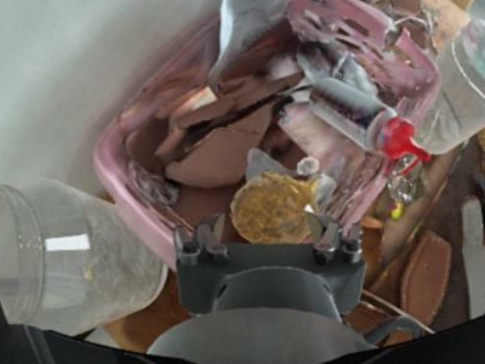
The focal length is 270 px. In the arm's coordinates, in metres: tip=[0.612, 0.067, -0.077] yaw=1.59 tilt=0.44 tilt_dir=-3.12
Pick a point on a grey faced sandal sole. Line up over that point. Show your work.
Grey faced sandal sole: pixel (479, 280)
Going straight down, the gripper lands at: (265, 215)
Error right in the picture ≈ 0.329 m
Error up in the picture ≈ -0.108 m
Picture right, in the arm's axes = (cos(yaw), sin(yaw)) = (cos(1.59), sin(1.59)) = (-0.019, 1.000)
Picture up, in the arm's axes = (-sin(yaw), cos(yaw)) = (-1.000, -0.019)
Move = error right · picture right + error up · picture up = 0.329 · (-0.019, 1.000) + (-0.108) · (-1.000, -0.019) = (0.102, 0.331) m
Target = tip + move = (0.612, 0.067) + (0.102, 0.331) = (0.714, 0.398) m
Distance to move = √(0.102² + 0.331²) = 0.346 m
Lined up before moving (within 0.02 m)? 0.346 ≥ 0.02, so no
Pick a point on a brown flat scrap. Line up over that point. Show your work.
Brown flat scrap: pixel (207, 113)
Going straight down, the gripper lands at: (265, 215)
Error right in the picture ≈ -0.065 m
Error up in the picture ≈ 0.120 m
Picture right, in the arm's axes = (cos(yaw), sin(yaw)) = (cos(1.59), sin(1.59)) = (-0.019, 1.000)
Picture up, in the arm's axes = (-sin(yaw), cos(yaw)) = (-1.000, -0.019)
Move = error right · picture right + error up · picture up = -0.065 · (-0.019, 1.000) + 0.120 · (-1.000, -0.019) = (-0.119, -0.067) m
Target = tip + move = (0.612, 0.067) + (-0.119, -0.067) = (0.493, 0.000) m
Distance to move = √((-0.119)² + (-0.067)²) = 0.137 m
Lined up before moving (within 0.02 m)? 0.137 ≥ 0.02, so no
